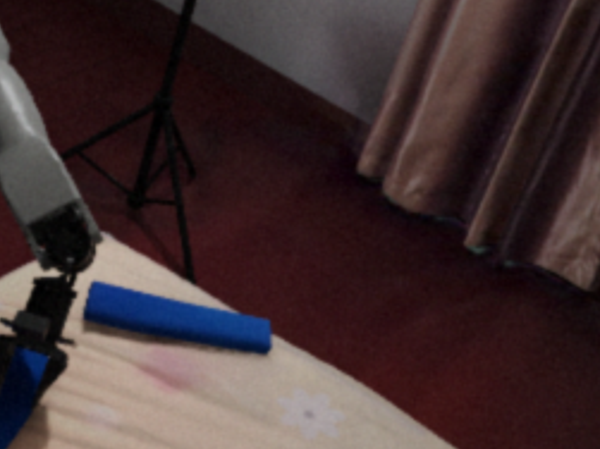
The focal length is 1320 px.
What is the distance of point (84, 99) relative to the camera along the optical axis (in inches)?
137.25

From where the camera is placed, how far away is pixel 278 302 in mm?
3028

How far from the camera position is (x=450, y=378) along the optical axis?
2.985 metres

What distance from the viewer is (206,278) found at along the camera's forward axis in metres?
3.022

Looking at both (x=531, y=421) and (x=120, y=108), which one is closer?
(x=531, y=421)

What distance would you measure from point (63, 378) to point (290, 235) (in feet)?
4.669

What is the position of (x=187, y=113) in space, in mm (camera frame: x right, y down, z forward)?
(-304, -300, 3578)

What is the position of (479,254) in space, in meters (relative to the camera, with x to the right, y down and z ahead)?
(0.466, 0.078, 3.435)

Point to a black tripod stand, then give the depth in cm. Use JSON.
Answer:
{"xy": [166, 115], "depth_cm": 294.7}

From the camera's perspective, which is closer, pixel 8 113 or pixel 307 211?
pixel 8 113

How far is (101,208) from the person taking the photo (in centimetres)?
311.9

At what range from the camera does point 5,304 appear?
197.2cm

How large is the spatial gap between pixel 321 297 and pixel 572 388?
2.051 feet

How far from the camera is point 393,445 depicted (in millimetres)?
1963

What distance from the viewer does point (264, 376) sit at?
200.4 cm

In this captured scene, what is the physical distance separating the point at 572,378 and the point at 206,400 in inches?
56.21

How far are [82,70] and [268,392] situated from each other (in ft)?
6.031

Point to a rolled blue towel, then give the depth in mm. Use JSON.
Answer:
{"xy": [132, 302], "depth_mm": 2005}

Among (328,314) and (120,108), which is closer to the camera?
(328,314)
